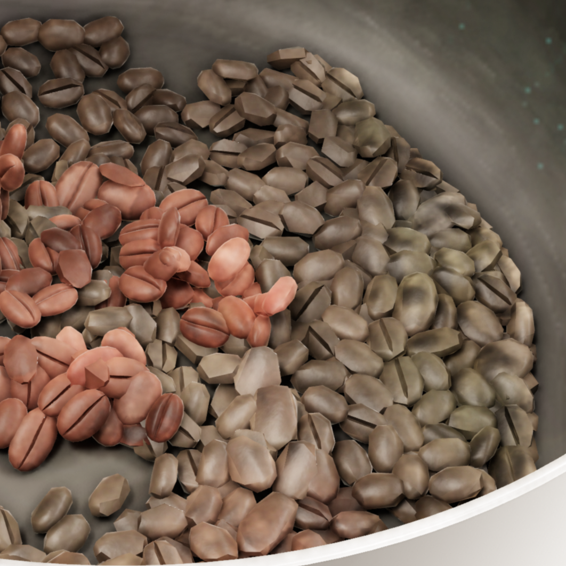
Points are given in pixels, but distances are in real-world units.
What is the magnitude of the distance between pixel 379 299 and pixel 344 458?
4.3cm

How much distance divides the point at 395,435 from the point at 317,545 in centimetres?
3.1

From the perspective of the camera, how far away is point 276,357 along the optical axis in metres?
0.45

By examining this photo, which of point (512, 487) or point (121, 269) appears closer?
point (512, 487)

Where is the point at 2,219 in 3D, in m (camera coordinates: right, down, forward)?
(-0.059, -0.013, 0.472)

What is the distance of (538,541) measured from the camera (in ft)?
1.12

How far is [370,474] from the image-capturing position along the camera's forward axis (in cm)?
44.1

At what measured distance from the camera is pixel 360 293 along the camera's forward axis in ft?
1.54

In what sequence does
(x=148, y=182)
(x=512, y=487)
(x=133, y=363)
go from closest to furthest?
(x=512, y=487), (x=133, y=363), (x=148, y=182)

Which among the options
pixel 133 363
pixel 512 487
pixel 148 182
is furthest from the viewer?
pixel 148 182

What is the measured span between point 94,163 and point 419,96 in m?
0.08

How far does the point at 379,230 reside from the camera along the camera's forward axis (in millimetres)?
483

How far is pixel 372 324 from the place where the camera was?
46.8 cm

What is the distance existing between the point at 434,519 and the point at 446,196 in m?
0.18

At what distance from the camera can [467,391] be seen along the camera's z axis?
0.46 metres

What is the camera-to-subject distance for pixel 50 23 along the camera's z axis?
51.0 cm

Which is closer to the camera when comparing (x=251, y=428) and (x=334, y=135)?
(x=251, y=428)

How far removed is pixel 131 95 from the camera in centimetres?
50.1

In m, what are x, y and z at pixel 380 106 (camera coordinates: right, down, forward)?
(0.022, -0.040, 0.511)

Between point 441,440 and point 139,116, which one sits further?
point 139,116

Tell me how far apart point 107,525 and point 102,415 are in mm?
22

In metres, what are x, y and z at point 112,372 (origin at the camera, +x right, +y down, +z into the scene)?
(-0.034, 0.018, 0.442)

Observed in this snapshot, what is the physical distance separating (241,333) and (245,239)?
0.079 feet
